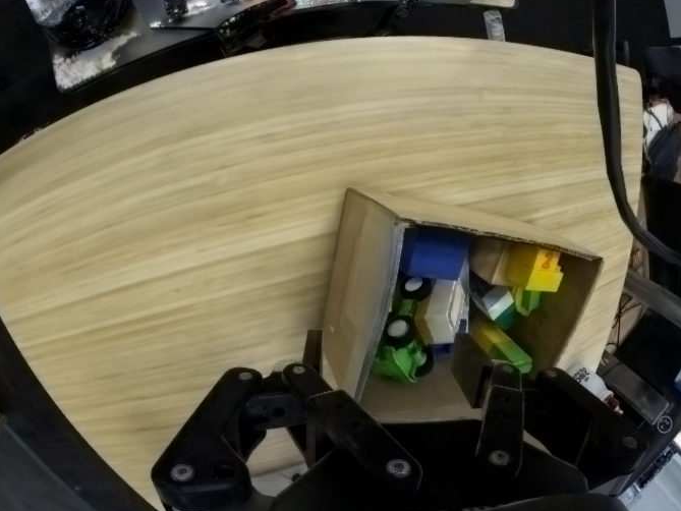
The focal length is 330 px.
Does pixel (107,308) or pixel (118,168) sit farther from the camera?
=> Pixel (107,308)
Depth reading at pixel (382,370)?
=> About 279mm
I'd like the distance from the camera to pixel (646,190).
=> About 468mm
